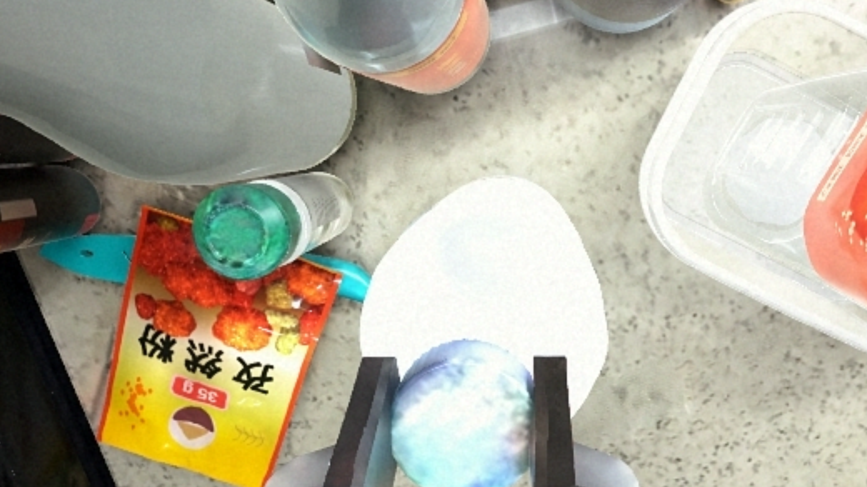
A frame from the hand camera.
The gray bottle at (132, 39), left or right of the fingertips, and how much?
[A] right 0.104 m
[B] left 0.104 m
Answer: [B] left 0.104 m
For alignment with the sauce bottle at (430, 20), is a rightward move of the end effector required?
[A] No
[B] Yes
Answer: [A] No
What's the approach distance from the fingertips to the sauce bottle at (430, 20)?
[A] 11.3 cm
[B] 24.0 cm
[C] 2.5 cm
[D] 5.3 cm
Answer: [A] 11.3 cm
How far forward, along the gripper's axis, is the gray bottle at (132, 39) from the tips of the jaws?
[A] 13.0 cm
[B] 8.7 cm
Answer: [B] 8.7 cm
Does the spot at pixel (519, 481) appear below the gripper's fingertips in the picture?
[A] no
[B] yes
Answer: [B] yes
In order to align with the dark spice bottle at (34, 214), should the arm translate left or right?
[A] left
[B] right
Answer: [A] left
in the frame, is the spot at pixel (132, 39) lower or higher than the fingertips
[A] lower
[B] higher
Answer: [B] higher
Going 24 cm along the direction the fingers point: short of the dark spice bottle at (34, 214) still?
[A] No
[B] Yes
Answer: [A] No
